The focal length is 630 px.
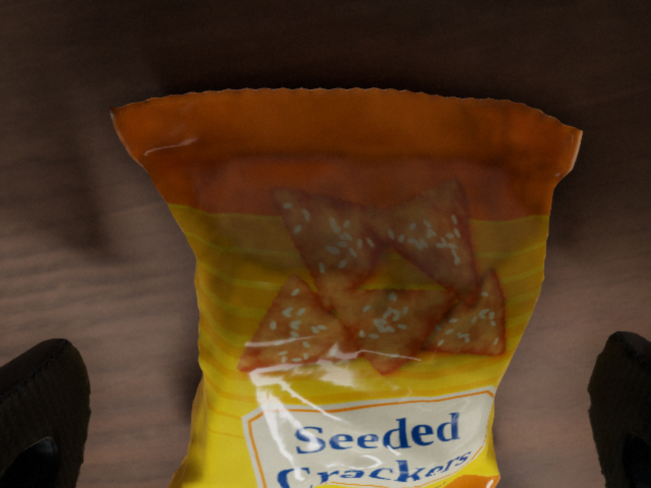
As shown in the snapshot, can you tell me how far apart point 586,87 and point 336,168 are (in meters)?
0.04

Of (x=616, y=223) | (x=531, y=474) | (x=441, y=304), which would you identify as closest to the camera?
(x=441, y=304)

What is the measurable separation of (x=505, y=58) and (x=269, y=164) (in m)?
0.04

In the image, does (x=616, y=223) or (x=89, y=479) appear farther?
(x=89, y=479)

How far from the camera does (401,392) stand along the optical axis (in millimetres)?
94

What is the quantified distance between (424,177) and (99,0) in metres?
0.06

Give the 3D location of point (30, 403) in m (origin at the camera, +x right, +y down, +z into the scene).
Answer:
(-0.037, 0.020, 0.079)

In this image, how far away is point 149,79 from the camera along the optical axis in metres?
0.10

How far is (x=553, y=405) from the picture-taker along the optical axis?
128 mm

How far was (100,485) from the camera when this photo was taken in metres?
0.14

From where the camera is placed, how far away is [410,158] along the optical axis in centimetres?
9.6

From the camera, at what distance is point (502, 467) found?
135 millimetres

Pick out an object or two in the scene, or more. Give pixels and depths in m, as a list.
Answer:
- small yellow snack packet (292, 206): 0.089 m

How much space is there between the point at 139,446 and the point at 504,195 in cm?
9.1

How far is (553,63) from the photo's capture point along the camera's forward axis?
0.331ft

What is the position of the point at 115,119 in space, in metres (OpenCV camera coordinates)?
(-0.027, -0.016, 0.083)

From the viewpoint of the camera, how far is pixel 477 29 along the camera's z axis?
0.10 meters

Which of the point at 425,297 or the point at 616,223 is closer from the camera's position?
the point at 425,297
